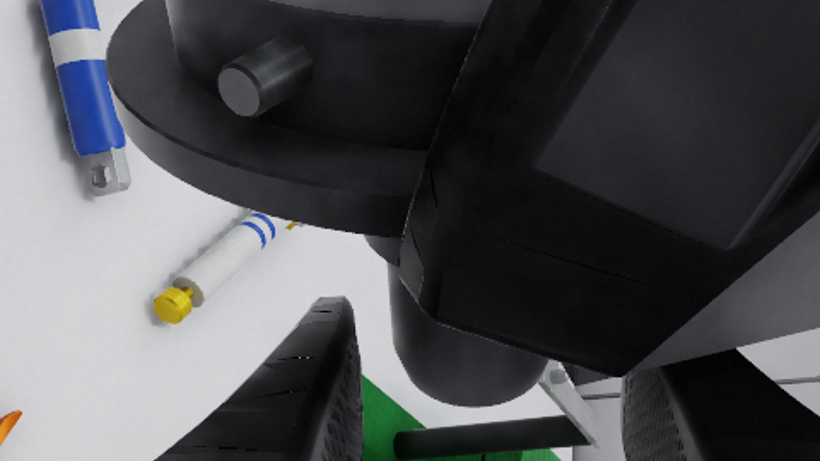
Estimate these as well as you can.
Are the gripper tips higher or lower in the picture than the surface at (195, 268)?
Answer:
lower
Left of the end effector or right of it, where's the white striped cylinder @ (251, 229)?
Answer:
left
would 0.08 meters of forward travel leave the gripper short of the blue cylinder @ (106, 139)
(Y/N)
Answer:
Y
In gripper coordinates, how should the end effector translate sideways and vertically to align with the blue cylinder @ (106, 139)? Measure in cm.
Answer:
12.0 centimeters to the left, then 2.9 centimeters down
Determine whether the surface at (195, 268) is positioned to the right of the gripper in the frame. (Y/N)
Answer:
N
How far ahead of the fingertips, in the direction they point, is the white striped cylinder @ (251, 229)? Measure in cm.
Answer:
20.6 centimeters
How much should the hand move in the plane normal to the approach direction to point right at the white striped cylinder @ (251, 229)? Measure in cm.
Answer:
8.8 centimeters to the left, then 8.1 centimeters down
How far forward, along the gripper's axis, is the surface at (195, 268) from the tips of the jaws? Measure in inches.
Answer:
7.0 inches
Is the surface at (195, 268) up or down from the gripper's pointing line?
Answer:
down
